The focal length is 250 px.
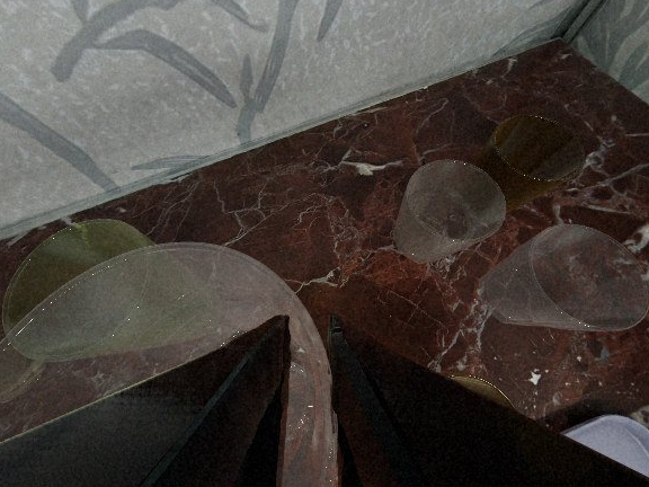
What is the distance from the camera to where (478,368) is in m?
0.248

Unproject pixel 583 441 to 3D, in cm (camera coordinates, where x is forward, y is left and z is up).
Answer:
(22.2, -22.7, -17.4)

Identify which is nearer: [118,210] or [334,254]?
[334,254]

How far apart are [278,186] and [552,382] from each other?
1.191ft

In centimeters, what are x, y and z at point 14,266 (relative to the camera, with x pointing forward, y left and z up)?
(29.2, 37.8, -2.8)

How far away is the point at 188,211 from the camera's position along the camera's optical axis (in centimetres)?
31.8

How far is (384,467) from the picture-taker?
16mm

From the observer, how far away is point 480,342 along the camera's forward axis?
25.7cm

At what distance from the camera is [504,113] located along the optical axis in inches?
14.85

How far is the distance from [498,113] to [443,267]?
269mm

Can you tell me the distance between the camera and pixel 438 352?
0.833 ft

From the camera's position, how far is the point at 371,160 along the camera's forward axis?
346 millimetres

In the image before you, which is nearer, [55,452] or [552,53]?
[55,452]

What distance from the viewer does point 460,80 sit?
0.404 m

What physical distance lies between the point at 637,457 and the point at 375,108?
46.5 cm

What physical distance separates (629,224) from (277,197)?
430mm
